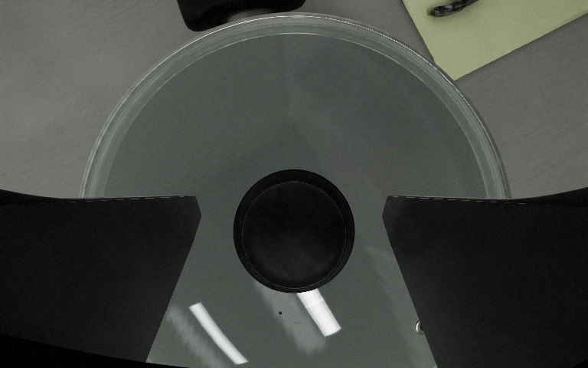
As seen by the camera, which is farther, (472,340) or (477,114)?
(477,114)

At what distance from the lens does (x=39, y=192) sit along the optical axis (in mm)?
279

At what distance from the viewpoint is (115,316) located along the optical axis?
67mm

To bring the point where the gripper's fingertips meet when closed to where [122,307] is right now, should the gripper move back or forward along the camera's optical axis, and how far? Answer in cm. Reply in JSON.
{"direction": "back", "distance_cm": 4.9}

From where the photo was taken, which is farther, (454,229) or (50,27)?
(50,27)

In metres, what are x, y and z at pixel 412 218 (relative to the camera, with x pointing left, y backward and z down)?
(-0.037, -0.092, 0.011)

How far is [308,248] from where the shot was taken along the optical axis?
119 mm

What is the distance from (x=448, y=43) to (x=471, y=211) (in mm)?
281

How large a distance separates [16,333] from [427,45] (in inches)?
12.99

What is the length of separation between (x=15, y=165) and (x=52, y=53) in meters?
0.113

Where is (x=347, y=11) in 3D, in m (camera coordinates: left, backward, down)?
(-0.052, -0.287, -0.168)

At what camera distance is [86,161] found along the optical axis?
11.03 inches

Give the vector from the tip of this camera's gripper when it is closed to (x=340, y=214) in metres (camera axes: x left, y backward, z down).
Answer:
(-0.021, -0.006, 0.004)

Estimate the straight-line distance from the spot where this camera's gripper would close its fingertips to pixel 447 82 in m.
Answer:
0.122

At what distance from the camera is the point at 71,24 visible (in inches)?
11.30

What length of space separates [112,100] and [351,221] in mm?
264

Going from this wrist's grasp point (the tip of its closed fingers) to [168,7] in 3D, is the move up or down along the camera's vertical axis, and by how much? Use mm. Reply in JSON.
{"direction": "up", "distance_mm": 180}

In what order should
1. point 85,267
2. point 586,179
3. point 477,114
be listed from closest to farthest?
point 85,267, point 477,114, point 586,179

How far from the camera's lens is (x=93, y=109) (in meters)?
0.283

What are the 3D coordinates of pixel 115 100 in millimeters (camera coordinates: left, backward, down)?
(171, -283, -80)

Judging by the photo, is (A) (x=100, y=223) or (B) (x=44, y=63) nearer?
(A) (x=100, y=223)

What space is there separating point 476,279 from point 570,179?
0.309 m

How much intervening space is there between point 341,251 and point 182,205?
0.065 meters

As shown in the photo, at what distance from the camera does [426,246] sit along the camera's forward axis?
3.31 inches

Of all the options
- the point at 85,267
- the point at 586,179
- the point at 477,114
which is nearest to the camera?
the point at 85,267

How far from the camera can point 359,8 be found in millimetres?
287

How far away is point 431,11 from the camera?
0.904 feet
